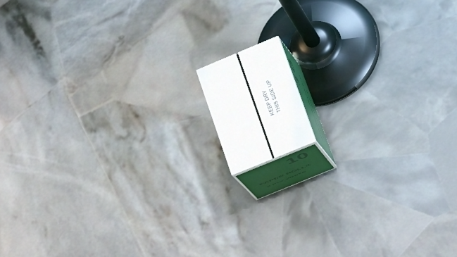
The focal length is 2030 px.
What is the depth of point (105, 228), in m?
4.587
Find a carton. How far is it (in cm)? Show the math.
Pixel: (259, 134)
Edge pixels: (240, 51), (290, 186)
Size in pixels = sqrt((290 - 240)^2 + (186 - 51)^2) = 144 px
Real size ≈ 31.7 cm
Distance from the camera = focal length * real size / size in pixels = 2030 * 31.7 / 144 = 446.9 cm
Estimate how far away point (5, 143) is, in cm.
475.0
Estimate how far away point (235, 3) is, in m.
4.669
